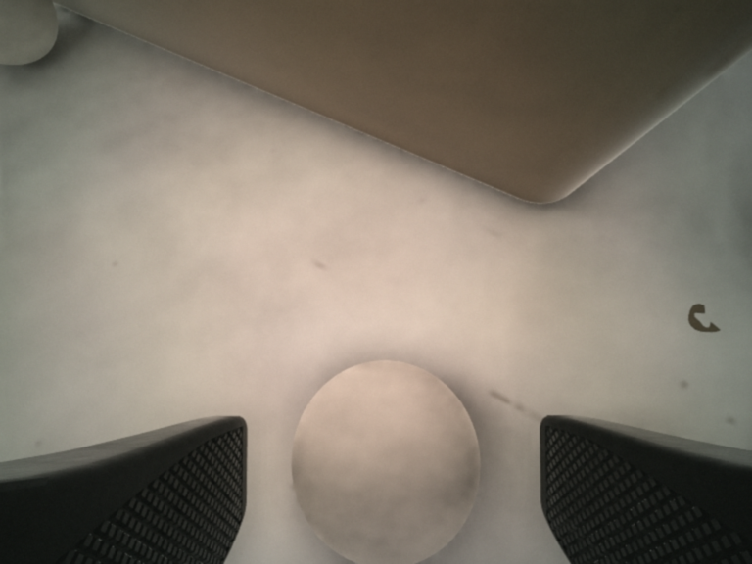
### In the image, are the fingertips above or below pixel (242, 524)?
above

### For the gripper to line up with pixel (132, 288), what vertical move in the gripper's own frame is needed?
1.5 inches up

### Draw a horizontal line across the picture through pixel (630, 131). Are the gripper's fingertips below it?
yes

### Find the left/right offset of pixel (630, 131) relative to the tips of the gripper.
2.2 inches right

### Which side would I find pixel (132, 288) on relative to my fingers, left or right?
left

